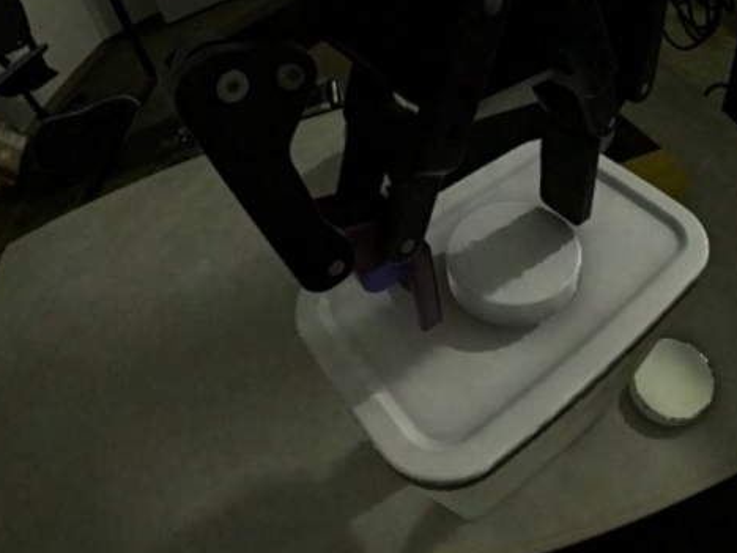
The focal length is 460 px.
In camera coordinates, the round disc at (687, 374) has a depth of 10.2 in.
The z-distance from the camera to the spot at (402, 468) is 5.2 in.
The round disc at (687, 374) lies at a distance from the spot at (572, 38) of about 10.7 in.
